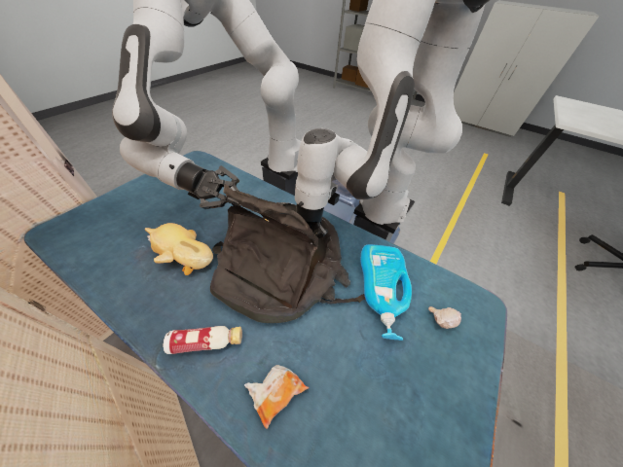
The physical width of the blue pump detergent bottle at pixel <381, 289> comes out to 136 mm.
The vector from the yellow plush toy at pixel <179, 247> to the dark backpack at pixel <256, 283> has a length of 243 mm.
